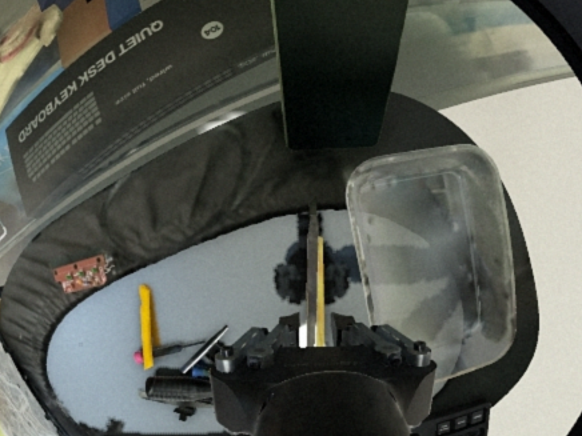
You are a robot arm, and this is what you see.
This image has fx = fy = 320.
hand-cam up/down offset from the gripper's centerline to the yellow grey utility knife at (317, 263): up by 3.7 cm
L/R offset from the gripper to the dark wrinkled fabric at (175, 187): left by 11.3 cm
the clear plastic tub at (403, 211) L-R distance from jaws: right by 7.0 cm
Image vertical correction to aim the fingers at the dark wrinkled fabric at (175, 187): up
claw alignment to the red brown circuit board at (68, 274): left by 23.1 cm and up by 2.6 cm
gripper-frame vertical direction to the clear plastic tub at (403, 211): up
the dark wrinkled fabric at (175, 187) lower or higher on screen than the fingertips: higher
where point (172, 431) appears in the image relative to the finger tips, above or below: below
